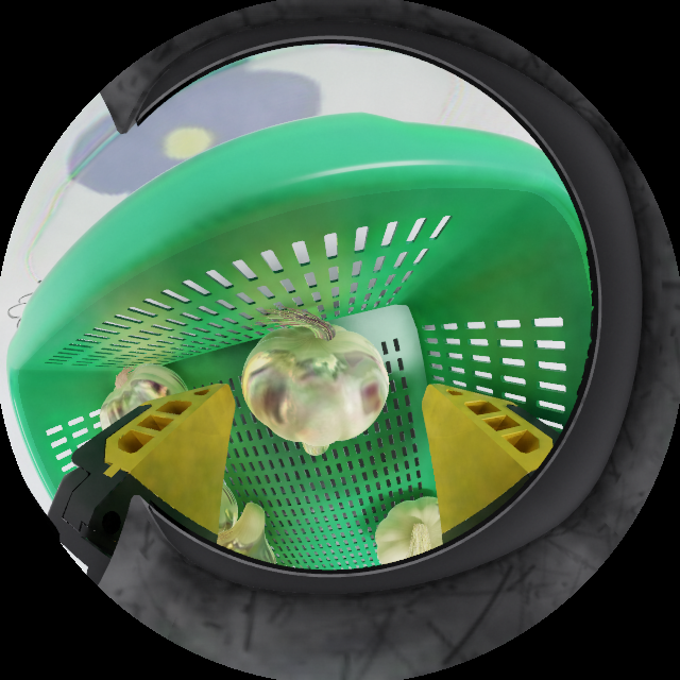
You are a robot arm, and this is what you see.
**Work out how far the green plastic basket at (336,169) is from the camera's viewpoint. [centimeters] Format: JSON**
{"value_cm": 3.0}

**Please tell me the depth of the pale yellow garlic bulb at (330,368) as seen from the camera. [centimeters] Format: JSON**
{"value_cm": 8.2}

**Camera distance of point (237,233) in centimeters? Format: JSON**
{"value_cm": 3.8}

